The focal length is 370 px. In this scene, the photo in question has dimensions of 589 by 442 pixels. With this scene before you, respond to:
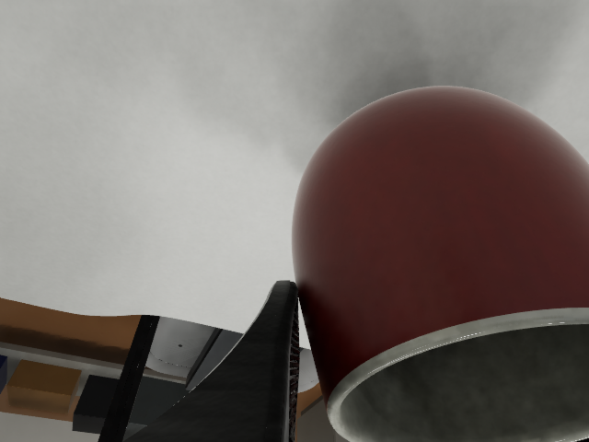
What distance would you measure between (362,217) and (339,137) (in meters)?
0.033

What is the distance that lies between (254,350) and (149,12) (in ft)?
0.427

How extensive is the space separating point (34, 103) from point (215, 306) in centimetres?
16.4

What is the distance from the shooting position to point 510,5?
13.6 centimetres

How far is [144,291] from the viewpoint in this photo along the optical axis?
0.255 meters

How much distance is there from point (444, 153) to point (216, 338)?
31.50 inches

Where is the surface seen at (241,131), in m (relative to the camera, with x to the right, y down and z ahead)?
(-0.025, -0.042, 0.171)

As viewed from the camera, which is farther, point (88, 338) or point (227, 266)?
point (88, 338)

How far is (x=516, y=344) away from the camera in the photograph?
0.123 metres

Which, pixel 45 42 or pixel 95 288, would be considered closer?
pixel 45 42

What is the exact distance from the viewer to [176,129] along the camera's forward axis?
0.170m

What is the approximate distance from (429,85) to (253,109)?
0.076m

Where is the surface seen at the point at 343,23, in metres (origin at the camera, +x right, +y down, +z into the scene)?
(0.019, -0.075, 0.140)

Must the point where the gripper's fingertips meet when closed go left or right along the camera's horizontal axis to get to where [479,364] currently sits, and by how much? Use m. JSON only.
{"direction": "right", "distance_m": 0.018}

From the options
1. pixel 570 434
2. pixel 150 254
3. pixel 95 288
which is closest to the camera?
pixel 570 434

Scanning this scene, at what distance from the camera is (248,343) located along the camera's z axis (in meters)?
0.075

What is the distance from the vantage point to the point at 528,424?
106mm

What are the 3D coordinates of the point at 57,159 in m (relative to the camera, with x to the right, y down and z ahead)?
(-0.116, -0.030, 0.182)

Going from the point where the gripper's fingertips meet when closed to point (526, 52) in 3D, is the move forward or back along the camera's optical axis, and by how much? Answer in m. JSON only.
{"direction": "forward", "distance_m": 0.037}

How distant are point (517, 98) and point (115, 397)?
0.594m

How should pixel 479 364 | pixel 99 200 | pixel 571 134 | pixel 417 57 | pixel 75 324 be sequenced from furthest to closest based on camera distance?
1. pixel 75 324
2. pixel 99 200
3. pixel 571 134
4. pixel 417 57
5. pixel 479 364

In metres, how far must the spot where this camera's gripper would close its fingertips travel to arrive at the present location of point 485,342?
0.036

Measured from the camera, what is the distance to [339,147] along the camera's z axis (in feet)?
0.335

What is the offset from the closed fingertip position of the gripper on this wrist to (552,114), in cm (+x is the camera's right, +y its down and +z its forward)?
(7.1, -7.1, 5.5)

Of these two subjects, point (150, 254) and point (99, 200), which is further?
point (150, 254)

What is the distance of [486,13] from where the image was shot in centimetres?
13.8

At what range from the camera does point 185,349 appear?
0.917 metres
